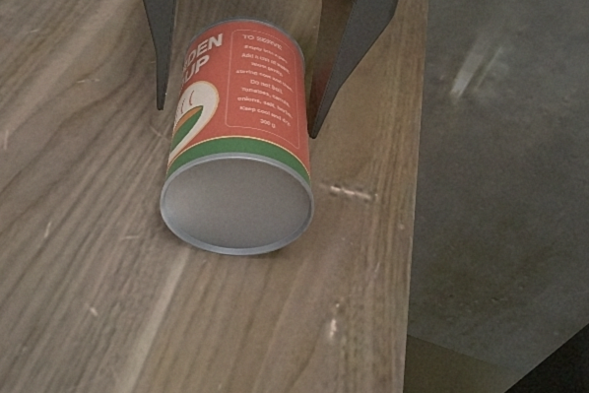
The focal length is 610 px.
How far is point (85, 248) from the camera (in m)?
0.274
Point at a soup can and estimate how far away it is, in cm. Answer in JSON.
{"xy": [232, 104], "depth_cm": 26.6}
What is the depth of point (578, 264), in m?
1.075
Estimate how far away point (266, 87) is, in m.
0.279
